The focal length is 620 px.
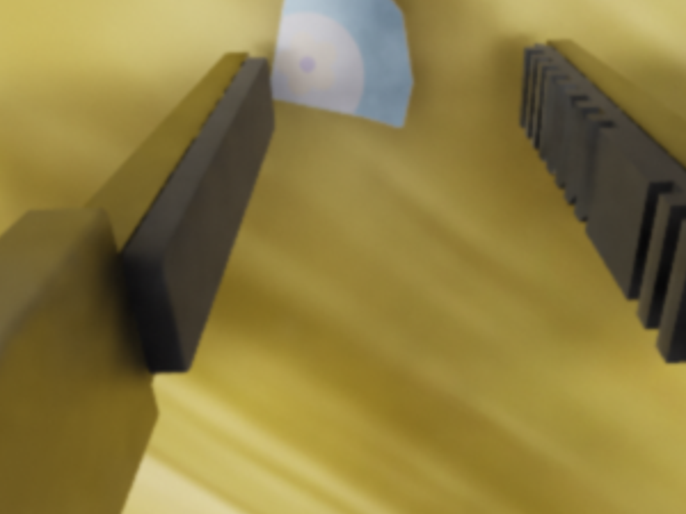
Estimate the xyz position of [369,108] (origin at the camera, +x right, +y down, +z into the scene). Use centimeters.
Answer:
(0.5, -2.9, 11.4)

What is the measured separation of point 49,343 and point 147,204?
0.058 feet

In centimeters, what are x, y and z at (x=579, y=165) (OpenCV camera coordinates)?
(2.7, -1.1, 6.8)

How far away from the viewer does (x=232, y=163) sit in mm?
66

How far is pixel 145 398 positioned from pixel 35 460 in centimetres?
1.6

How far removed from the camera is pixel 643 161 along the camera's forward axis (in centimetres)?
5.3

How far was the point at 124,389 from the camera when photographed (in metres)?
0.046

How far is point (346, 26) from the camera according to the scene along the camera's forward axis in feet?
0.356

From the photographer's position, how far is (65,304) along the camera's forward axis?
0.037 m

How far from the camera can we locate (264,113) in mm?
86

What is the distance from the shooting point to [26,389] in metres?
0.034

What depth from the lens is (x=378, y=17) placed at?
108mm

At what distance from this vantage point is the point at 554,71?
2.97 inches

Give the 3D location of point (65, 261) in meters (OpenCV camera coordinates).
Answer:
(-0.016, 0.000, 0.038)

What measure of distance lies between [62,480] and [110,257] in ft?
0.046
